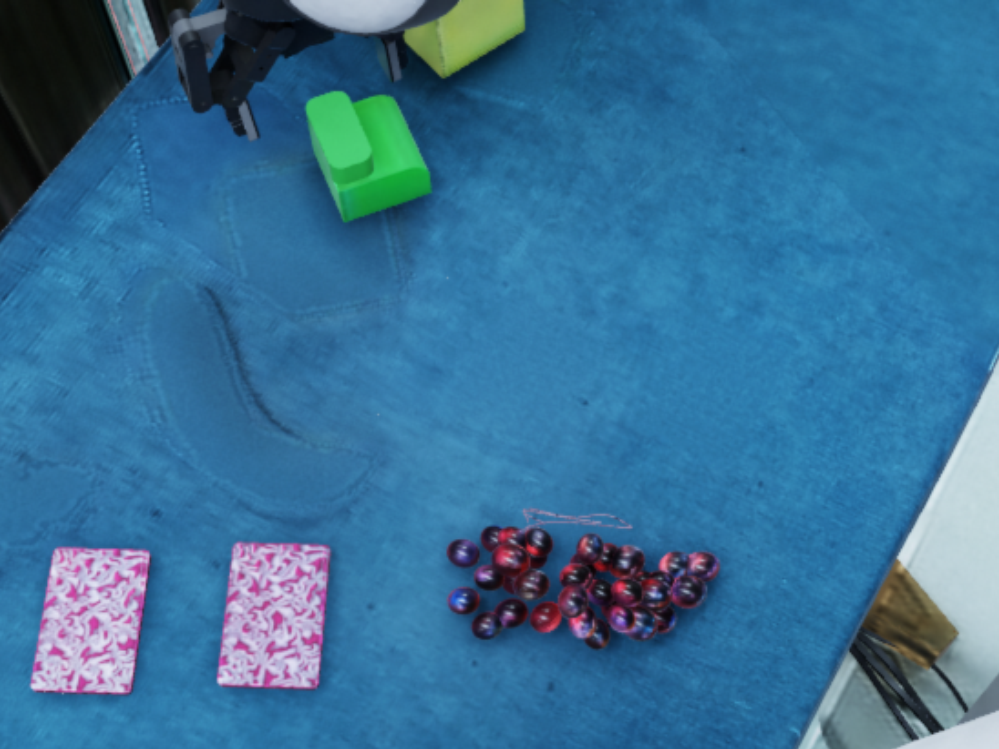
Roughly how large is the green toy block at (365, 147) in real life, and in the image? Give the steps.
True size ≈ 8.0 cm
Edges: (341, 91), (390, 205)
Apparent size = √((390 − 341)² + (205 − 91)²) = 124 px
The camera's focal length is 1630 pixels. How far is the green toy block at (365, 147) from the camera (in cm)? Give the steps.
Distance from the camera = focal length × true size / apparent size = 1630 × 8.0 / 124 = 105.2 cm
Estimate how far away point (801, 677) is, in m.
0.938
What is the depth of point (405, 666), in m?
0.946
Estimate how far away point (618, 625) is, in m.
0.920
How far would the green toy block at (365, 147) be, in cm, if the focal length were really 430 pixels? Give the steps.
Distance from the camera = focal length × true size / apparent size = 430 × 8.0 / 124 = 27.7 cm
